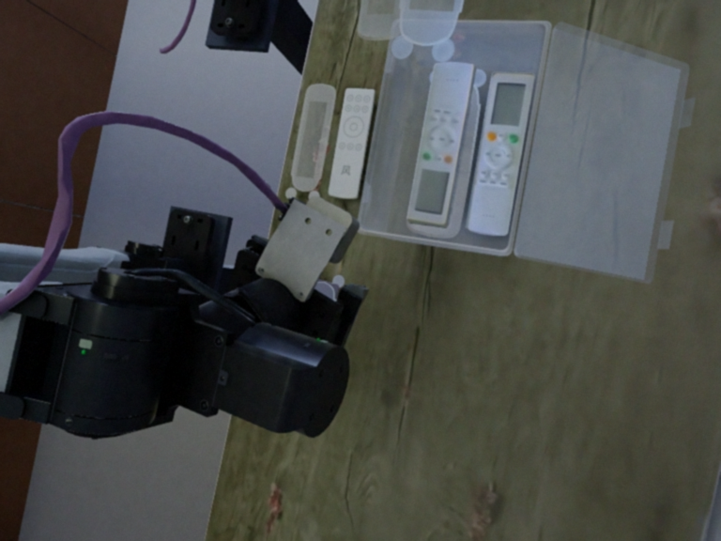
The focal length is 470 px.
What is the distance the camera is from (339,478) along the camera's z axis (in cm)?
63.6

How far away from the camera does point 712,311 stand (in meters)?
0.522

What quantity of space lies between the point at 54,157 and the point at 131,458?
105.0cm

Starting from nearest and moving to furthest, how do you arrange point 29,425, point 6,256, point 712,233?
point 6,256
point 712,233
point 29,425

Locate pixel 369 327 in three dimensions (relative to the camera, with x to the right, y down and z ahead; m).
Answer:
(0.012, 0.076, 0.635)

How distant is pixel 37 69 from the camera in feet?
4.850

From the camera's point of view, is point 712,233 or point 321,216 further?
point 712,233

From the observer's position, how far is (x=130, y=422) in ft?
0.811

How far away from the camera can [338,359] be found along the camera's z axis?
0.965ft

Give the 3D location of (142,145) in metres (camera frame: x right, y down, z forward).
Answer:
(-0.773, -0.444, 1.682)

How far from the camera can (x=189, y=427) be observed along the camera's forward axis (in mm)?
1562

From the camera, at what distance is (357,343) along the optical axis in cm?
63.9

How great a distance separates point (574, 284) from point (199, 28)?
159.0 centimetres

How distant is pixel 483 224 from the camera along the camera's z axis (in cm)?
57.6

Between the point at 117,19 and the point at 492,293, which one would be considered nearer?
the point at 492,293

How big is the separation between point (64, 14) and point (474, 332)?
1693mm

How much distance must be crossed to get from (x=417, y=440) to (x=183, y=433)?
1205 mm

